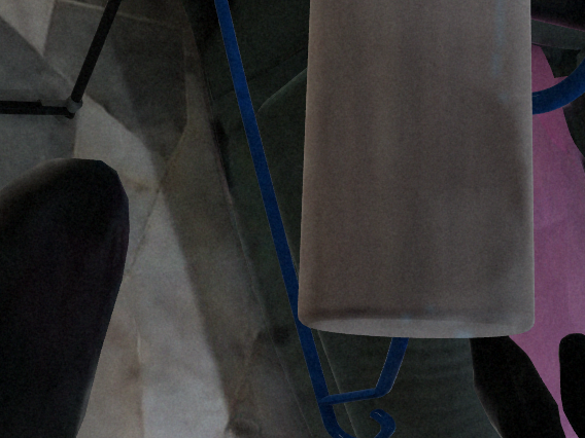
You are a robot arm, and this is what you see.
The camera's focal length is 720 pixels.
Tell me whether the blue hanger at pixel (237, 76) is closer to the camera than the surface at (280, 407).

yes

Tell me whether the surface at (419, 147) is closer to the camera than the surface at (97, 52).

yes

Tell me whether the surface at (119, 292) is closer to the camera than the surface at (389, 394).

no

Along the viewing direction, how far away is the surface at (351, 93)?

112 mm, roughly.

Find the depth of the surface at (417, 304).

The camera is 101 mm from the surface at (417, 304).

